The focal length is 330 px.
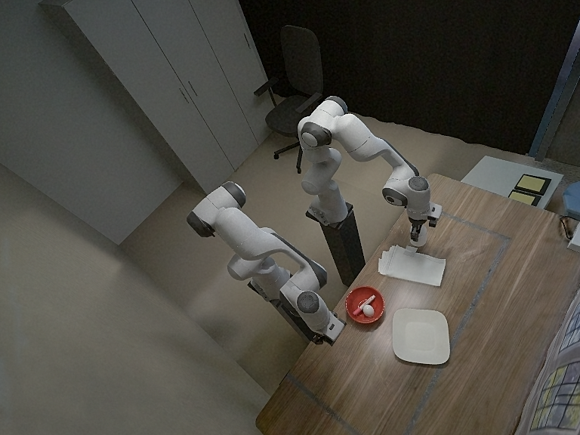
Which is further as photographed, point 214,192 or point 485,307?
point 485,307

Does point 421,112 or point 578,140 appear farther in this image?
point 421,112

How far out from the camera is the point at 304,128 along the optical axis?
47.32 inches

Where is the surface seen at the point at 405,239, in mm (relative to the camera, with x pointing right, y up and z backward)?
(561, -105, -1622)

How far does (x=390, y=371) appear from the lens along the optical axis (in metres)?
1.314

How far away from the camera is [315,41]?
8.538ft

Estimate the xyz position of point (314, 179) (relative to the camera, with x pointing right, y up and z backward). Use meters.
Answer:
(0.108, 0.169, -1.473)

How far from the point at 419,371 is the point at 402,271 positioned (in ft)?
1.382

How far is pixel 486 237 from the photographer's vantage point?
1512mm

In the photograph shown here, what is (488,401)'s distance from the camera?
1175 millimetres

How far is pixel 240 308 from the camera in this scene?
8.659 ft

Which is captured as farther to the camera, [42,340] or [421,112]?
[421,112]

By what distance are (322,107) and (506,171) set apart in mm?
1812

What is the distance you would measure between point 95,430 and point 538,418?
3.333 ft

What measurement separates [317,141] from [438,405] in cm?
105.2

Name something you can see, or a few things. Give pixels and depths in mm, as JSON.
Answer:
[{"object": "white cloth", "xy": [402, 261], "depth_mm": 1553}, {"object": "white dish", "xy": [419, 347], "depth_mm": 1331}, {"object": "red bowl", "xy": [364, 292], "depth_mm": 1503}]

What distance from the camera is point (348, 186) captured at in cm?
303.7

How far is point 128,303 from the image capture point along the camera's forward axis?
1.571 m
